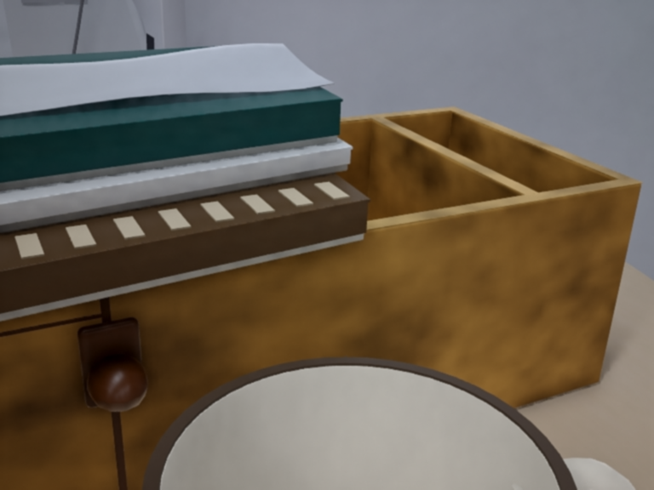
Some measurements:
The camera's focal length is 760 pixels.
Prompt: How far is the surface at (484, 31) from where the picture was taken?
Response: 52.7 in.

Prompt: What's the front-to-back distance from the white book at pixel (34, 212) to the white rectangular sheet at pixel (215, 63), relative to the camera?
Response: The white rectangular sheet at pixel (215, 63) is 2.8 in farther back.

Prompt: I need to know which is nearer the camera, the surface at (536, 434) or the surface at (362, 390).
Response: The surface at (536, 434), by the look of it.

Prompt: What's the depth to the surface at (540, 371)?
Response: 11.6 in or so.

